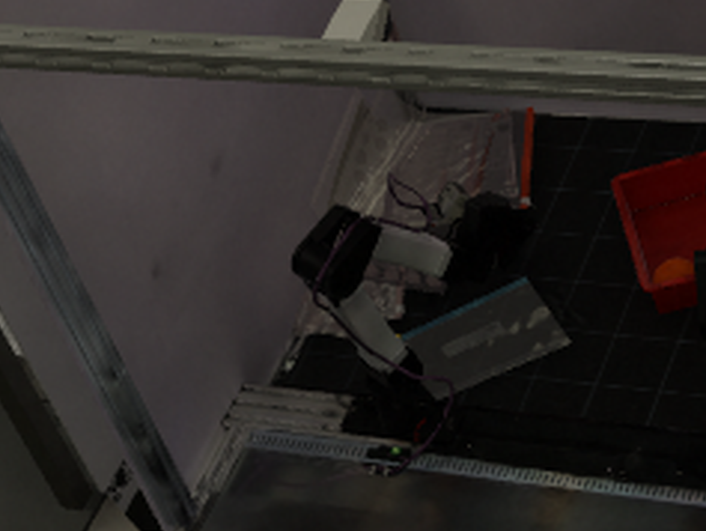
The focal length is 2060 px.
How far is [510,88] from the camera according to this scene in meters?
2.297

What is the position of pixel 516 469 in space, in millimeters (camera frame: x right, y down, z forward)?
(254, 317, 3185)

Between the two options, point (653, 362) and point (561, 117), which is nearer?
point (653, 362)

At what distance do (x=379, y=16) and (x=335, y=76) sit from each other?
0.091 m

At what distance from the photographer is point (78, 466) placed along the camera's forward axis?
336.0 cm

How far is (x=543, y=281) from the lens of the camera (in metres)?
3.472

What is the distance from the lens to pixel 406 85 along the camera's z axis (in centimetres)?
235.9

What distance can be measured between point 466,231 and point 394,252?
177mm

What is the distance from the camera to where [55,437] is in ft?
10.806

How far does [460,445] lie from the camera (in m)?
3.247

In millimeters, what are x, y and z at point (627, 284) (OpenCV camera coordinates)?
(457, 32, 3411)

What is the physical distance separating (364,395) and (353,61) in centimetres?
112.5

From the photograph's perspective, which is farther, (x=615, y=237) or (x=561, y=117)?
(x=561, y=117)

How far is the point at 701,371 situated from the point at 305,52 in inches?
42.92

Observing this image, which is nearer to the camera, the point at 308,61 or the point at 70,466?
the point at 308,61

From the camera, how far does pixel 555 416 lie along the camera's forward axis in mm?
3247

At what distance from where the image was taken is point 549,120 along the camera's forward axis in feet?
12.377
